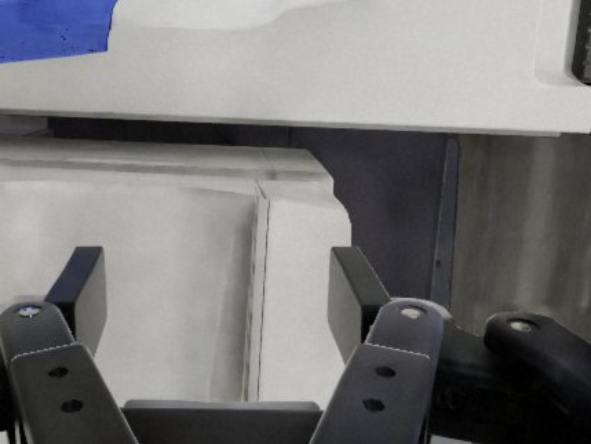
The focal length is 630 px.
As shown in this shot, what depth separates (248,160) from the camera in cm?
26.5

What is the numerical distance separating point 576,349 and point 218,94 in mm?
169

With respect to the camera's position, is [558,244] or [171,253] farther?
[558,244]

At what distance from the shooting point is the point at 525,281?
1373mm

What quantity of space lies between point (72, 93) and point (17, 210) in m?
0.06

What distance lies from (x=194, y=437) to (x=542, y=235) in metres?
1.36

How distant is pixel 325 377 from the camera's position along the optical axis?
220 mm

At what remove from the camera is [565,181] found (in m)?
1.33

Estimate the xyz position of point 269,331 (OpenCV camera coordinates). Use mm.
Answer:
(-9, 36, 212)

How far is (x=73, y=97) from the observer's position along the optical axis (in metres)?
0.24

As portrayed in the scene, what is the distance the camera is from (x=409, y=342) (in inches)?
4.45

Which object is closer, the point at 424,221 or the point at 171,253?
the point at 171,253

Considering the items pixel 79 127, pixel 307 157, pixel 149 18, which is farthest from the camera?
pixel 79 127

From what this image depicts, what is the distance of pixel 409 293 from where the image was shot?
0.45 metres

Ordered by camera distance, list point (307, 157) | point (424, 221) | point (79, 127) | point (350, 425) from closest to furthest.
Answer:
point (350, 425) < point (307, 157) < point (79, 127) < point (424, 221)

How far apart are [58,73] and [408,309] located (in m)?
0.18

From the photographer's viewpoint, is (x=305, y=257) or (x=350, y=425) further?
(x=305, y=257)

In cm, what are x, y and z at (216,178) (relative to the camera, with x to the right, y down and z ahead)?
(-2.9, -1.6, 23.1)

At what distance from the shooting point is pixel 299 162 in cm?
27.1

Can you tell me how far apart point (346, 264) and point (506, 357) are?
1.81 inches

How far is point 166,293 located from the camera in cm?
22.3

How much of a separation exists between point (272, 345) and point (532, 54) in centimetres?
15.2

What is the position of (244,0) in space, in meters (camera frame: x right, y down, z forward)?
(-0.020, -0.085, 0.237)
